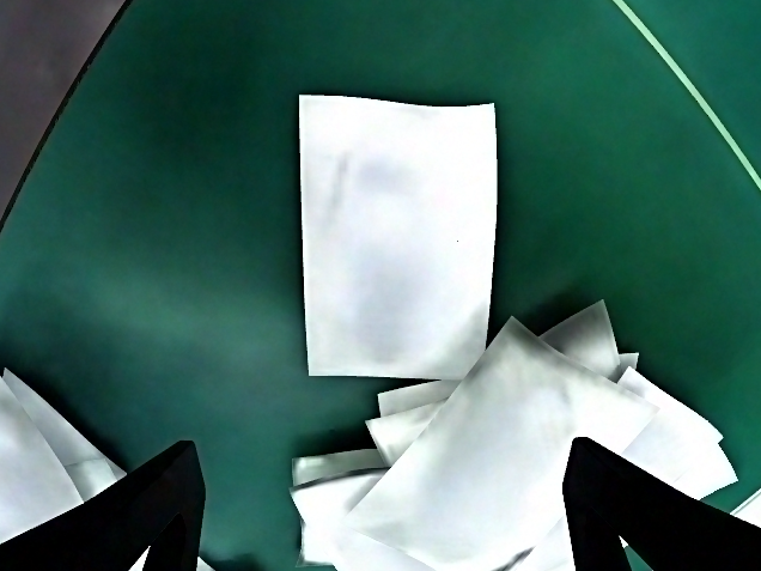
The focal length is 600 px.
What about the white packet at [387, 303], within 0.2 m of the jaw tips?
yes

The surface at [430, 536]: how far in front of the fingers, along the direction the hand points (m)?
0.039 m

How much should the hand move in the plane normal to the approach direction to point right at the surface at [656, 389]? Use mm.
right 86 mm, down 24 mm

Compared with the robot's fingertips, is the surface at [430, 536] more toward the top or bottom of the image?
bottom

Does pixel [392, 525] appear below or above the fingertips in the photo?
below

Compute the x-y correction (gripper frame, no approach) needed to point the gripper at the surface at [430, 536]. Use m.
right 0.014 m, down 0.065 m

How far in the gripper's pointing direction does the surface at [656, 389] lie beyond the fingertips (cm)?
5.6 cm

